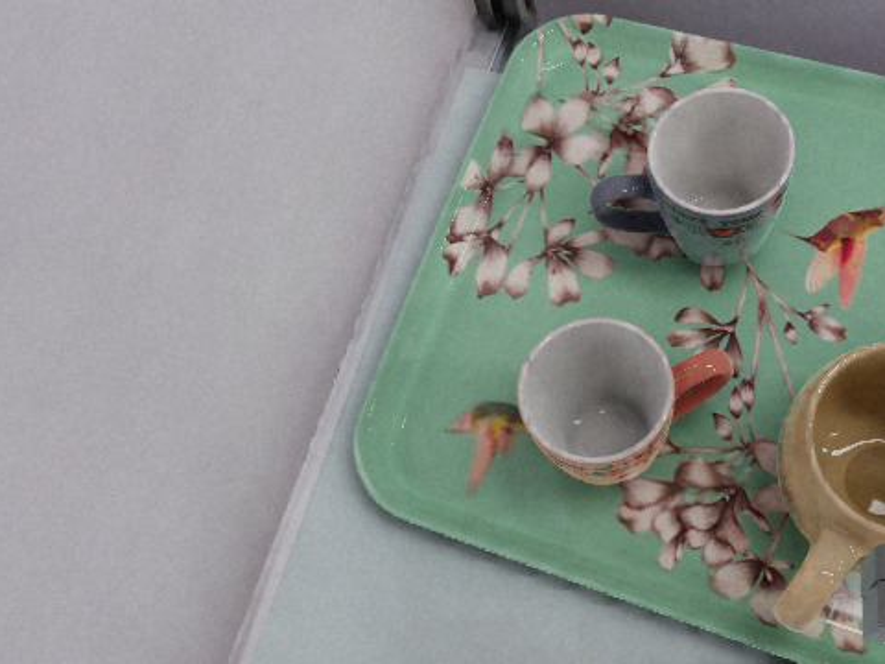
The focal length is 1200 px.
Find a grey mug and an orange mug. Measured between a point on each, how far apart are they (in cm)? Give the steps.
Grey mug: at (721, 214), depth ≈ 55.5 cm
Orange mug: at (594, 399), depth ≈ 61.4 cm
Difference in the image plane ≈ 10.4 cm
Depth difference = 61.4 − 55.5 = 5.9 cm
Total distance = √(difference in the image plane² + depth difference²) = √(10.4² + 5.9²) = 12.0 cm
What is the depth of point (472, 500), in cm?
61.8
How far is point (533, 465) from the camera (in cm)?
62.0
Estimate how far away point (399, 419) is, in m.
0.639
